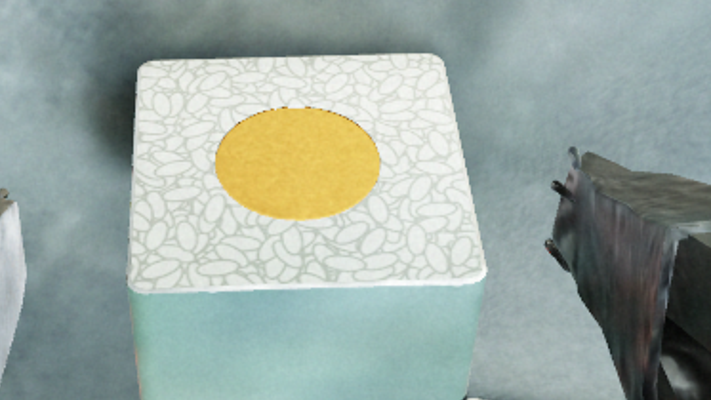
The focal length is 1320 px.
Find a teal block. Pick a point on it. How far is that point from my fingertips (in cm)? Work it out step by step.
Where the fingertips would meet: pixel (282, 196), depth ~ 14.8 cm
Teal block: pixel (260, 246), depth ~ 13.7 cm
Forward = object depth - fingertip depth = 13.7 - 14.8 = -1.1 cm
Right of the fingertips ~ -0.2 cm
Down from the fingertips ~ 0.5 cm
Total distance = sqrt(forward**2 + right**2 + down**2) = sqrt((-1.1)**2 + (-0.2)**2 + 0.5**2) = 1.2 cm
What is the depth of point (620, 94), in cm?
16.7
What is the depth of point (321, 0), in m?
0.154
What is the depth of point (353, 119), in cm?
15.1
